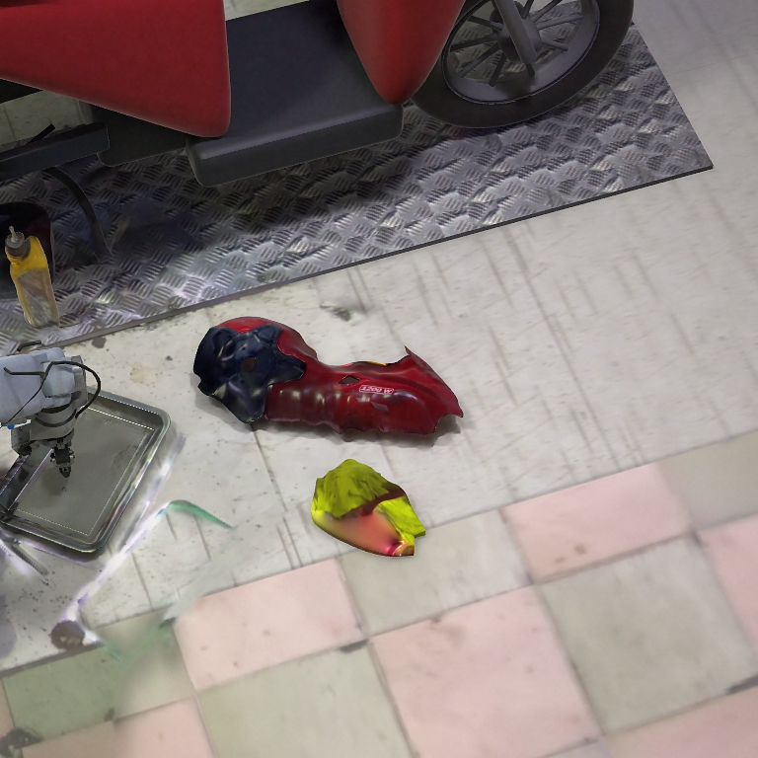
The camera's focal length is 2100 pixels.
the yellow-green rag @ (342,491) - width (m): 0.13
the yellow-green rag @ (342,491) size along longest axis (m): 0.20
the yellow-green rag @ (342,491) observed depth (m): 3.64
